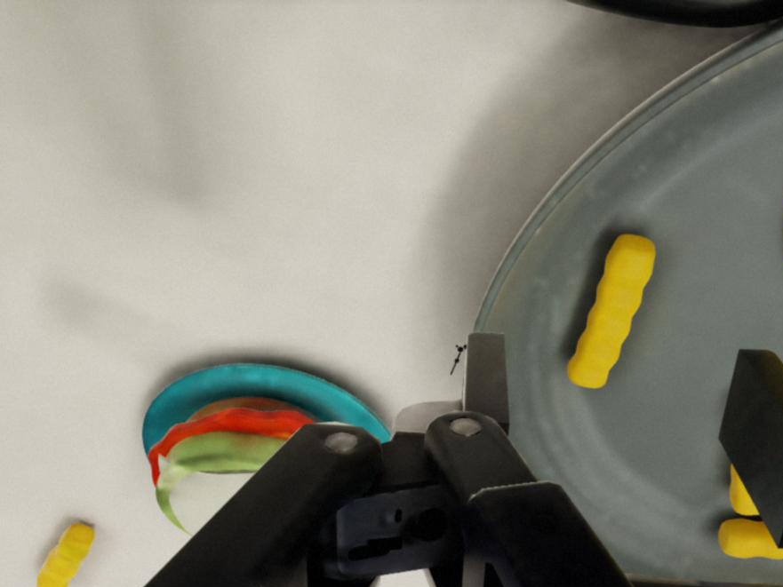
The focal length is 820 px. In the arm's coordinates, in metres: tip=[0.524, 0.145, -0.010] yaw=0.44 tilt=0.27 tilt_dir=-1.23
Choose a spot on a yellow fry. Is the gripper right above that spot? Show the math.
Yellow fry: at (613, 305)
Spot straight below the gripper: (589, 203)
Gap right in the picture ≈ 0.011 m
Gap up in the picture ≈ -0.029 m
Picture right, in the arm's axes = (cos(yaw), sin(yaw)) = (cos(0.44), sin(0.44)) = (0.905, 0.426)
Picture up, in the arm's axes = (-sin(yaw), cos(yaw)) = (-0.426, 0.905)
Move = gap right · picture right + gap up · picture up = 0.011 · (0.905, 0.426) + (-0.029) · (-0.426, 0.905) = (0.022, -0.022) m
Target = tip + move = (0.524, 0.145) + (0.022, -0.022) = (0.546, 0.123) m
Distance to move = √(0.022² + (-0.022)²) = 0.031 m
Lined up (within 0.02 m)? 0.031 ≥ 0.02, so no
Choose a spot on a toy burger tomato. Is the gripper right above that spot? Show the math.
Toy burger tomato: at (259, 419)
Spot straight below the gripper: (589, 203)
Gap right in the picture ≈ -0.099 m
Gap up in the picture ≈ -0.084 m
Picture right, in the arm's axes = (cos(yaw), sin(yaw)) = (cos(0.44), sin(0.44)) = (0.905, 0.426)
Picture up, in the arm's axes = (-sin(yaw), cos(yaw)) = (-0.426, 0.905)
Move = gap right · picture right + gap up · picture up = -0.099 · (0.905, 0.426) + (-0.084) · (-0.426, 0.905) = (-0.054, -0.118) m
Target = tip + move = (0.524, 0.145) + (-0.054, -0.118) = (0.470, 0.027) m
Distance to move = √((-0.054)² + (-0.118)²) = 0.130 m
Lined up (within 0.02 m)? 0.130 ≥ 0.02, so no
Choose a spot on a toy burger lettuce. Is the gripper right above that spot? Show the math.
Toy burger lettuce: at (214, 444)
Spot straight below the gripper: (589, 203)
Gap right in the picture ≈ -0.114 m
Gap up in the picture ≈ -0.091 m
Picture right, in the arm's axes = (cos(yaw), sin(yaw)) = (cos(0.44), sin(0.44)) = (0.905, 0.426)
Picture up, in the arm's axes = (-sin(yaw), cos(yaw)) = (-0.426, 0.905)
Move = gap right · picture right + gap up · picture up = -0.114 · (0.905, 0.426) + (-0.091) · (-0.426, 0.905) = (-0.064, -0.131) m
Target = tip + move = (0.524, 0.145) + (-0.064, -0.131) = (0.460, 0.014) m
Distance to move = √((-0.064)² + (-0.131)²) = 0.146 m
Lined up (within 0.02 m)? 0.146 ≥ 0.02, so no
